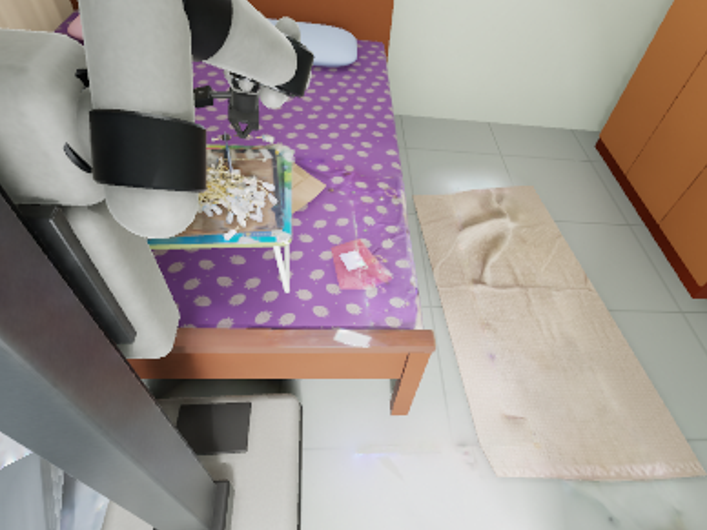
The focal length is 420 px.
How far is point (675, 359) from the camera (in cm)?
179.6
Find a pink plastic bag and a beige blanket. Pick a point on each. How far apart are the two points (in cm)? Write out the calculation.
Pink plastic bag: at (372, 268), depth: about 128.2 cm
Beige blanket: at (584, 408), depth: about 158.6 cm
Difference in the image plane: about 92.9 cm
Depth difference = 158.6 - 128.2 = 30.4 cm
Distance = sqrt(difference in the image plane^2 + depth difference^2) = sqrt(92.9^2 + 30.4^2) = 97.7 cm
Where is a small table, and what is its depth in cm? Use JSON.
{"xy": [285, 172], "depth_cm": 109.7}
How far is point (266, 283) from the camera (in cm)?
121.4
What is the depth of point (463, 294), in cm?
184.9
